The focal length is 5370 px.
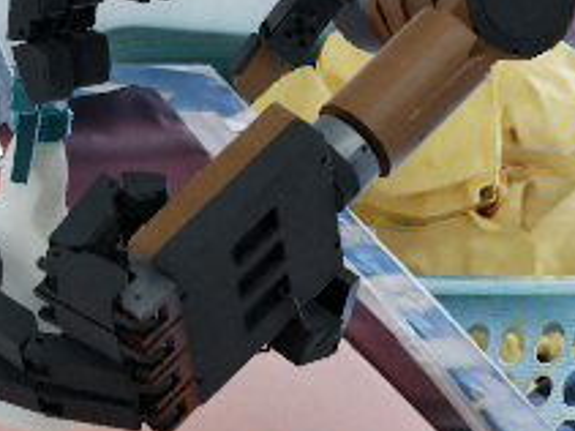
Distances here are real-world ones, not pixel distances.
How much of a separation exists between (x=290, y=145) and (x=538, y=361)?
0.970m

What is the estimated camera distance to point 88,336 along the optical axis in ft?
9.142

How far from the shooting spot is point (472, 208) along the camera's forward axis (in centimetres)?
397.1

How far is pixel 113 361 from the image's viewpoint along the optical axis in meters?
2.792

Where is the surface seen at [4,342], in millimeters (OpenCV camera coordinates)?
(-149, 67, 2816)

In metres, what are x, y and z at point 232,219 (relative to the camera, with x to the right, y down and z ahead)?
(-0.028, 0.002, 2.759)

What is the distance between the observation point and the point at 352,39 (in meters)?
2.994

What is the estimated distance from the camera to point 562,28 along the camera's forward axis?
9.556 ft

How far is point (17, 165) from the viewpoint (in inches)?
110.76

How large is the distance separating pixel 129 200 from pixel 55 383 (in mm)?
107

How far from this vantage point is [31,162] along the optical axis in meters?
2.813

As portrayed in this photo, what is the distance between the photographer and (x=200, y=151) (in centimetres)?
358.0

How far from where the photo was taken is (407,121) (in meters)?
2.843

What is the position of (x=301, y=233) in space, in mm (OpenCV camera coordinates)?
(7, 9, 2826)
